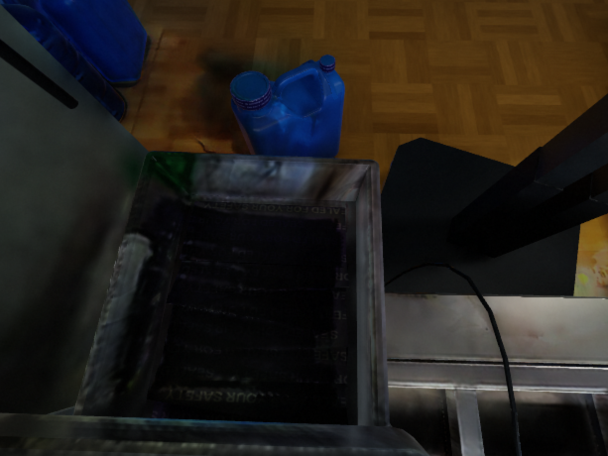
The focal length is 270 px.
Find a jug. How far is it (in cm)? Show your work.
Pixel: (307, 116)
Opposite edges: (231, 106), (343, 106)
Apparent size = 343 - 231 = 112 px
Physical size: about 36.1 cm
Distance = focal length * physical size / apparent size = 270 * 36.1 / 112 = 87.0 cm
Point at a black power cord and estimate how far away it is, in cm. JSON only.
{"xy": [518, 445], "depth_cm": 26.6}
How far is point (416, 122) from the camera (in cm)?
124.0
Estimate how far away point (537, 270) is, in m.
0.78
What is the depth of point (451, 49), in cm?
138.2
